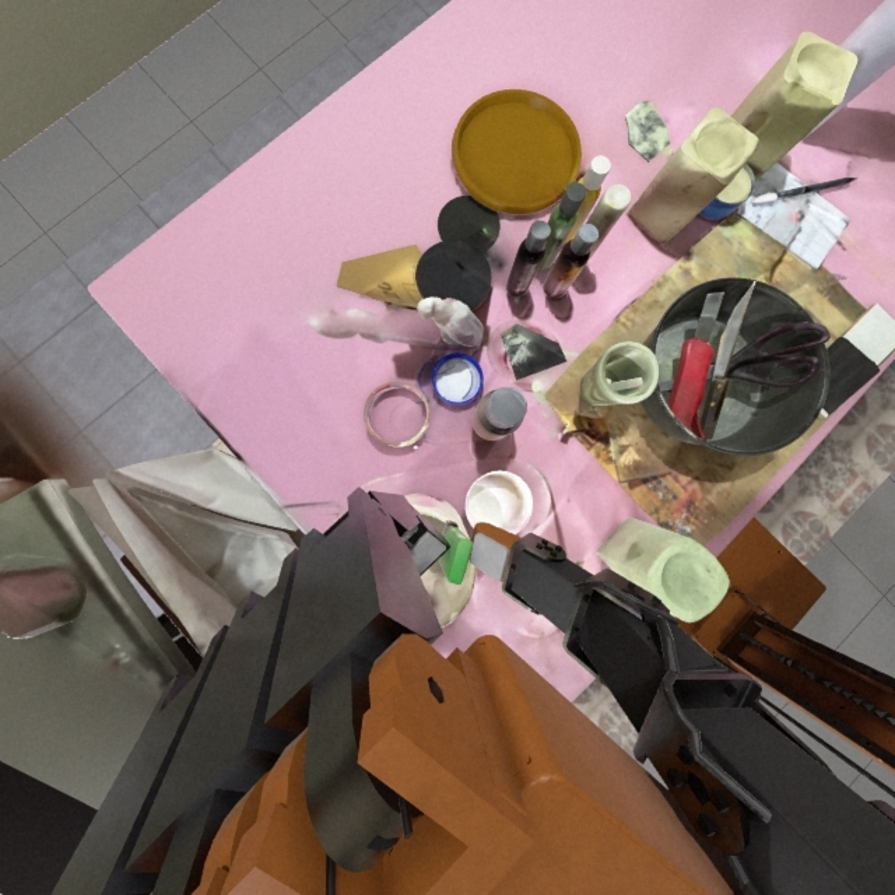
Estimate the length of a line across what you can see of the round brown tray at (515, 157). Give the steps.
Real span ~ 19.7 cm
Edge pixels: (452, 152), (581, 152)
Span in the image = 581 - 452 = 129 px
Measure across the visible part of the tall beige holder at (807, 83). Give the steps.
Real span ~ 10.1 cm
Edge pixels: (763, 76), (814, 127)
Span in the image = sqrt((814 - 763)**2 + (127 - 76)**2) = 72 px
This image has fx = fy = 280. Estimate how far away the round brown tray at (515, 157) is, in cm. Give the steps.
Depth = focal length * real span / span in the image = 280 * 19.7 / 129 = 42.8 cm
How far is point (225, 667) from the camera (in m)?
0.084
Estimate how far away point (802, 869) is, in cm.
6.2
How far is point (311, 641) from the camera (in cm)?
6.5
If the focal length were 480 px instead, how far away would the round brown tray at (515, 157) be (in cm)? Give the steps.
Depth = focal length * real span / span in the image = 480 * 19.7 / 129 = 73.3 cm
